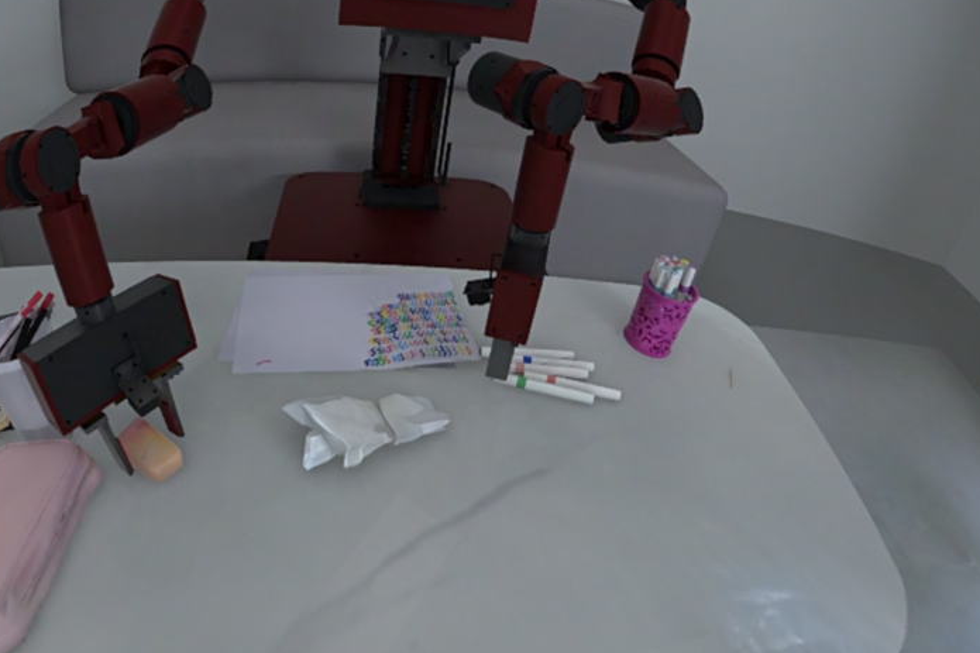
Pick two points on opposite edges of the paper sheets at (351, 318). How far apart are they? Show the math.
Real size: about 31.0 cm
Opposite edges: (231, 321), (463, 317)
Size in pixels = sqrt((463 - 231)^2 + (321 - 317)^2) = 232 px
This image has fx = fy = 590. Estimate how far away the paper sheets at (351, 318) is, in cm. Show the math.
Depth = focal length * real size / size in pixels = 590 * 31.0 / 232 = 78.8 cm
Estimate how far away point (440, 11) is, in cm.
76.0
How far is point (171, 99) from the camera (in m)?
0.513
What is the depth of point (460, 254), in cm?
111.2
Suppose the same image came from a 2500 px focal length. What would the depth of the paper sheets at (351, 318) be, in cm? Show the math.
Depth = focal length * real size / size in pixels = 2500 * 31.0 / 232 = 334.1 cm
